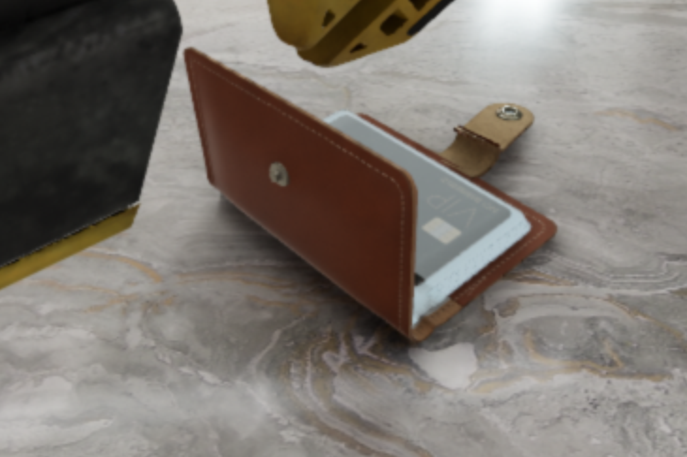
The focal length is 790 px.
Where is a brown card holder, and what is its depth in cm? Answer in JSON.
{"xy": [292, 162], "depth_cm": 24.7}
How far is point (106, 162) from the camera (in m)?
0.120
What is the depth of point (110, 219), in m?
0.127
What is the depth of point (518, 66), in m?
0.384
